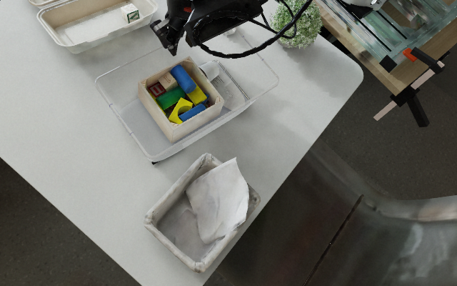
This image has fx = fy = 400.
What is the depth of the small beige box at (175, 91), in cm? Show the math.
Real size ≈ 14.5 cm
Edge pixels: (160, 70), (200, 125)
Apparent size = √((200 - 160)² + (125 - 70)²) = 68 px
Distance from the camera = focal length · real size / apparent size = 400 · 14.5 / 68 = 85.3 cm
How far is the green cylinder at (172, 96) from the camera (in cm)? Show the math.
Real size ≈ 6.3 cm
Edge pixels: (158, 105), (183, 90)
Apparent size = √((183 - 158)² + (105 - 90)²) = 29 px
Distance from the camera = focal length · real size / apparent size = 400 · 6.3 / 29 = 86.9 cm
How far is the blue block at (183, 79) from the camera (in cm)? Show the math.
Real size ≈ 6.5 cm
Edge pixels: (174, 67), (192, 91)
Apparent size = √((192 - 174)² + (91 - 67)²) = 30 px
Distance from the camera = focal length · real size / apparent size = 400 · 6.5 / 30 = 86.7 cm
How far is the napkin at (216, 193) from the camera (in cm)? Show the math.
Real size ≈ 12.0 cm
Edge pixels: (207, 172), (231, 230)
Apparent size = √((231 - 207)² + (230 - 172)²) = 63 px
Distance from the camera = focal length · real size / apparent size = 400 · 12.0 / 63 = 76.2 cm
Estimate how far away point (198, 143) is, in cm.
86.6
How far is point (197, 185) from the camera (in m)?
0.776
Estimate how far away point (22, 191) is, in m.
1.451
